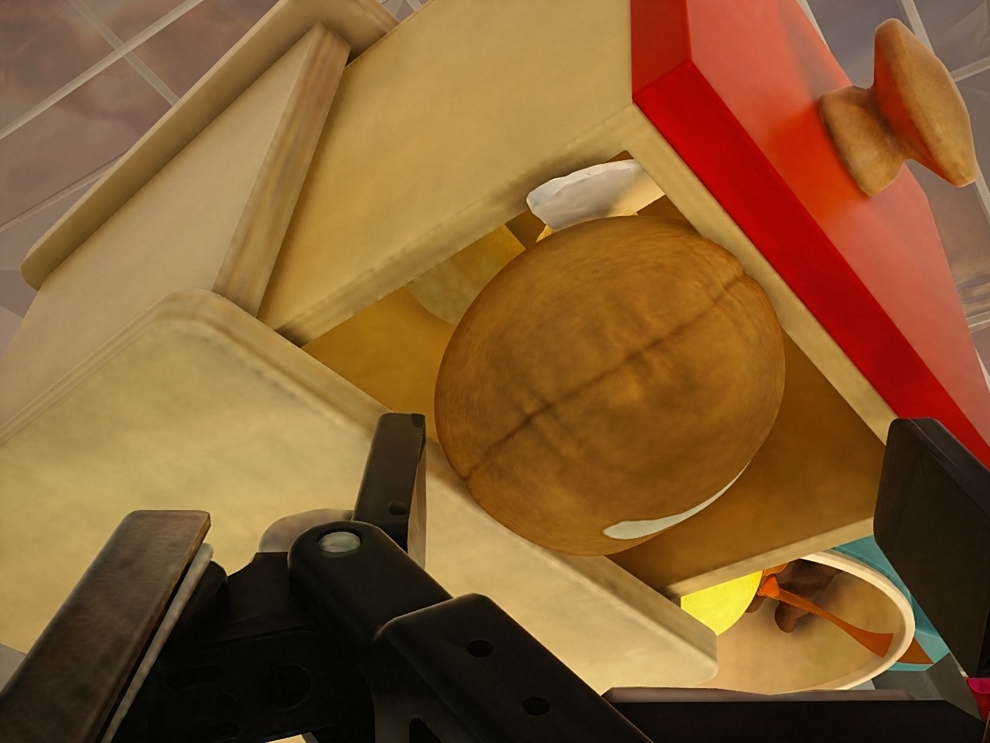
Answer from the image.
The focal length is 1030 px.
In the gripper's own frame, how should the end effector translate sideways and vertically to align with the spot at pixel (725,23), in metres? Right 0.010 metres and up 0.067 metres
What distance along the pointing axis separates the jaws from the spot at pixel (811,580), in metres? 0.151 metres
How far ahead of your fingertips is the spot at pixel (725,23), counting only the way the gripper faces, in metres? 0.010 metres
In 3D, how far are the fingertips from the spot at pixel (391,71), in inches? 3.8 inches
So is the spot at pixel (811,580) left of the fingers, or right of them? Right
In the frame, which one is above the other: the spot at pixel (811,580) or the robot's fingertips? The robot's fingertips
